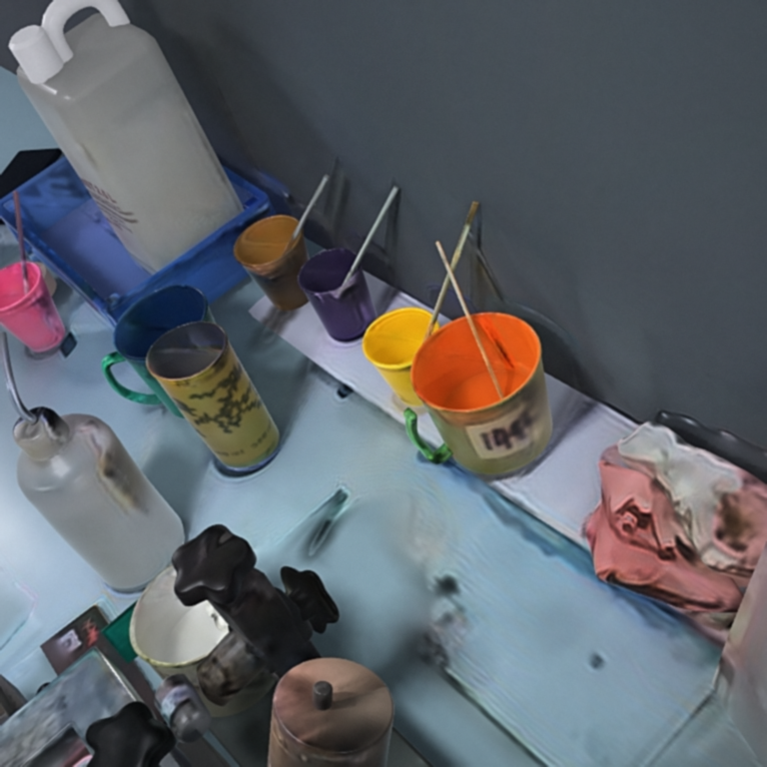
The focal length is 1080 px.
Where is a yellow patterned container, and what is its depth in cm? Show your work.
Location: (203, 376)
Edge pixels: (170, 330), (268, 456)
Span in the image = √((268 − 170)² + (456 − 330)²) = 160 px
True span ≈ 13.3 cm
Distance from the camera = focal length × true span ÷ span in the image = 1080 × 13.3 ÷ 160 = 89.8 cm
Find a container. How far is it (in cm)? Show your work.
Location: (460, 401)
Edge pixels: (463, 316), (486, 474)
Span in the image = √((486 − 463)² + (474 − 316)²) = 160 px
True span ≈ 12.3 cm
Distance from the camera = focal length × true span ÷ span in the image = 1080 × 12.3 ÷ 160 = 83.0 cm
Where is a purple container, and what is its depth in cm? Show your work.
Location: (349, 300)
Edge pixels: (319, 252), (361, 336)
Span in the image = √((361 − 319)² + (336 − 252)²) = 94 px
True span ≈ 8.4 cm
Distance from the camera = focal length × true span ÷ span in the image = 1080 × 8.4 ÷ 94 = 96.5 cm
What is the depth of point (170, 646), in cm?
72.0
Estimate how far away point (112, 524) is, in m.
0.80
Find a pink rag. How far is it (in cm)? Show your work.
Location: (691, 508)
Edge pixels: (649, 597), (700, 448)
Span in the image = √((700 − 649)² + (597 − 448)²) = 157 px
True span ≈ 10.4 cm
Distance from the camera = focal length × true span ÷ span in the image = 1080 × 10.4 ÷ 157 = 71.5 cm
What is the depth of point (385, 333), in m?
0.90
